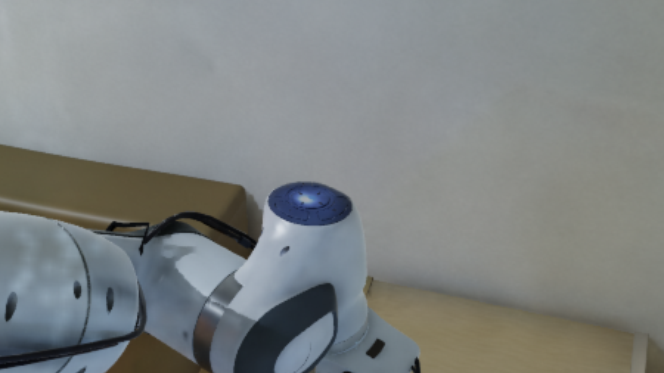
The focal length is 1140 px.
closer one (the point at (537, 276), the point at (115, 310)): The point at (115, 310)
the point at (521, 294) depth from viewpoint: 1.61 m
the point at (306, 317) camera range: 0.89 m
measured depth of the point at (472, 269): 1.62 m
the point at (514, 14) range from camera: 1.38 m
